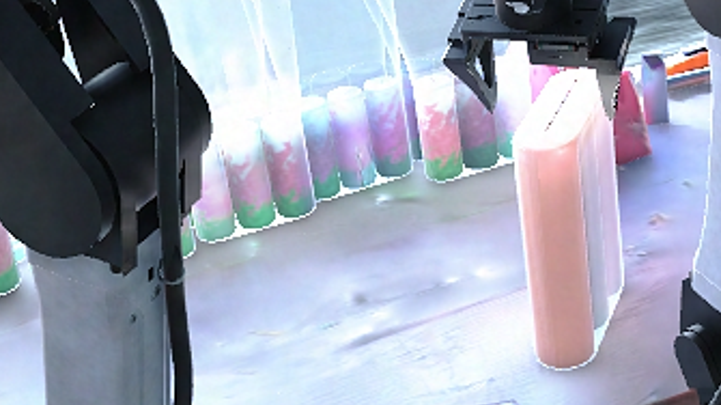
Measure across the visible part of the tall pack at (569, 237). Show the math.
True size ≈ 23.1 cm
Endpoints: (557, 73), (580, 365)
Size in the image = √((580 − 557)² + (365 − 73)²) = 293 px
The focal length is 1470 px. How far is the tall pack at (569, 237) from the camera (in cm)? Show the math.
Distance from the camera = focal length × true size ÷ size in the image = 1470 × 23.1 ÷ 293 = 115.9 cm
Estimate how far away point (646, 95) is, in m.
1.532
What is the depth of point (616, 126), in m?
1.454
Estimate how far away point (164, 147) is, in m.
0.629
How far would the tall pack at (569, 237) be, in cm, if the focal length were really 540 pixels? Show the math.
Distance from the camera = focal length × true size ÷ size in the image = 540 × 23.1 ÷ 293 = 42.6 cm
